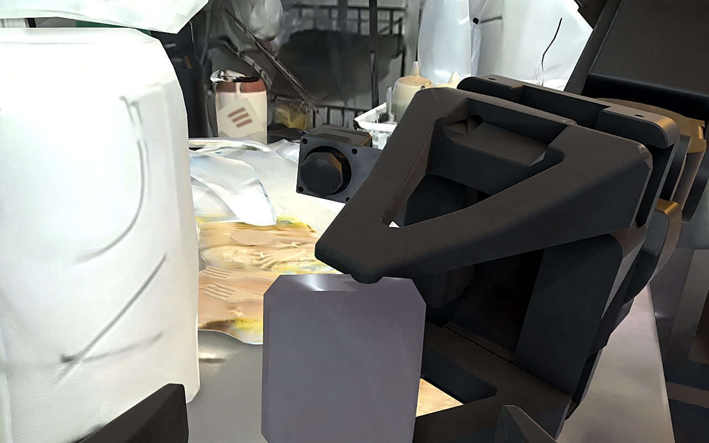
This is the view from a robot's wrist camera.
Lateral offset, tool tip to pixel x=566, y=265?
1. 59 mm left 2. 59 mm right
2.
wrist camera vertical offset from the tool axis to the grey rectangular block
13 mm up
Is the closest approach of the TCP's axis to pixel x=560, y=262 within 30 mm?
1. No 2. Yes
1.
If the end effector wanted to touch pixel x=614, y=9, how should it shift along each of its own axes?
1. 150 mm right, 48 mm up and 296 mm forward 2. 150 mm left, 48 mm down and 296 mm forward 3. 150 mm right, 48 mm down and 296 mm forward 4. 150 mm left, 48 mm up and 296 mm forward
1.
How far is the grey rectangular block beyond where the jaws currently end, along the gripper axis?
12 mm
